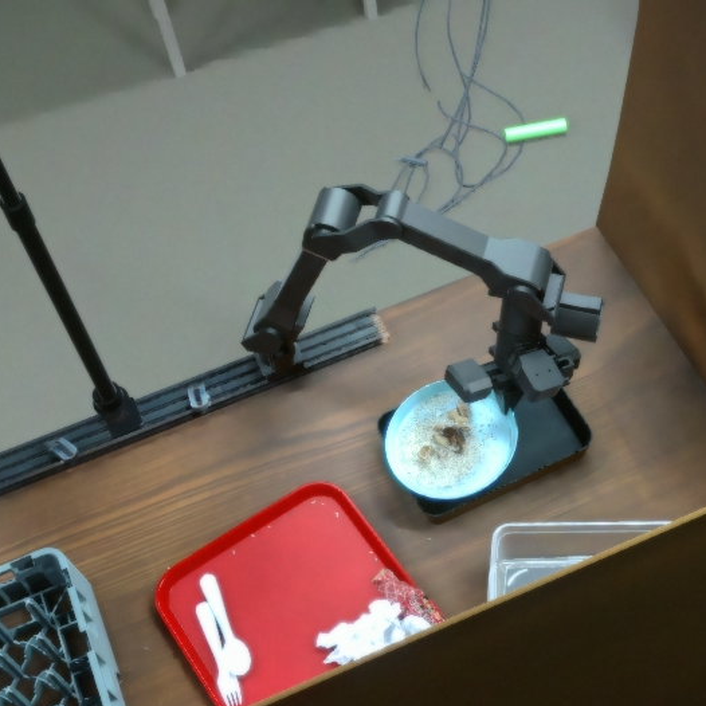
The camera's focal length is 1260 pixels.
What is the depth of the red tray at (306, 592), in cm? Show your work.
Physical span ~ 30.4 cm
Opposite edges: (186, 659), (381, 538)
Span in pixels = sqrt((381 - 186)**2 + (659 - 538)**2) = 229 px
Depth = focal length * physical span / span in pixels = 1260 * 30.4 / 229 = 167.3 cm
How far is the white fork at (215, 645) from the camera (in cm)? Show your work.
Physical span ~ 13.4 cm
Opposite edges: (201, 602), (231, 692)
Span in pixels = sqrt((231 - 201)**2 + (692 - 602)**2) = 95 px
Depth = focal length * physical span / span in pixels = 1260 * 13.4 / 95 = 177.7 cm
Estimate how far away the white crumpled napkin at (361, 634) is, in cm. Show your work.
Physical span ~ 10.6 cm
Opposite edges: (330, 653), (399, 612)
Span in pixels = sqrt((399 - 330)**2 + (653 - 612)**2) = 80 px
Depth = focal length * physical span / span in pixels = 1260 * 10.6 / 80 = 166.9 cm
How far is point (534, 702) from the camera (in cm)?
104.9
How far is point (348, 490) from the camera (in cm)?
179.8
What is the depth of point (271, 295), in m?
1.759
